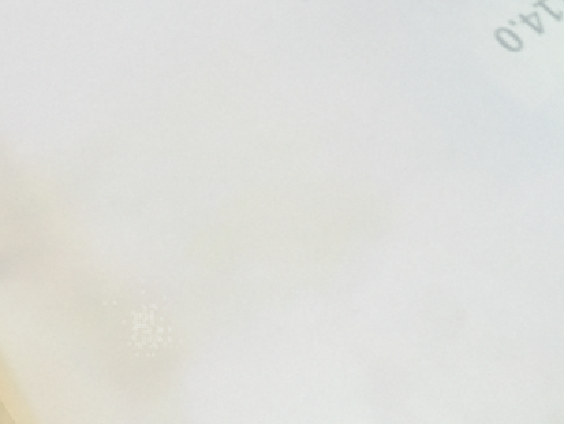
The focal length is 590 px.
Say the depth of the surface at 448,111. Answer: I'd estimate 15.5 cm.
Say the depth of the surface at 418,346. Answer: I'd estimate 12.4 cm.
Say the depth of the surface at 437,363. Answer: I'd estimate 12.3 cm.
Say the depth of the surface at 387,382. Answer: I'd estimate 11.9 cm.
